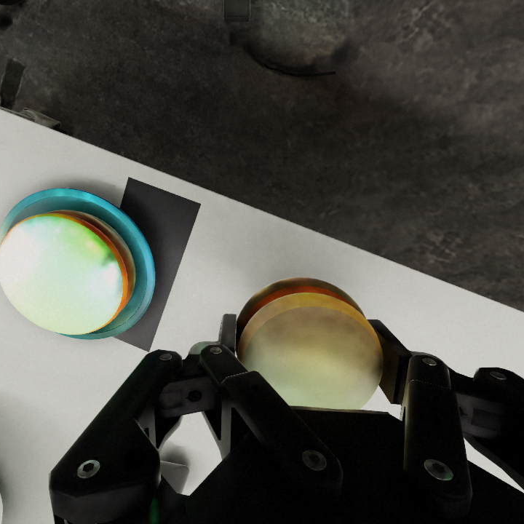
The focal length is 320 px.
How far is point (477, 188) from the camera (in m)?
0.925
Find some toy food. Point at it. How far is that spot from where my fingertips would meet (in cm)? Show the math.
Where the fingertips would meet: pixel (298, 330), depth ≈ 16.9 cm
Toy food: pixel (52, 265), depth ≈ 17.5 cm
Forward = object depth - fingertip depth = 17.5 - 16.9 = 0.6 cm
Right of the fingertips ≈ -13.3 cm
Down from the fingertips ≈ -3.4 cm
Straight-line distance = √(forward² + right² + down²) = √(0.6² + (-13.3)² + (-3.4)²) = 13.7 cm
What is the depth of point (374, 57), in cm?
85.6
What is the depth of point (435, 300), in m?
0.203
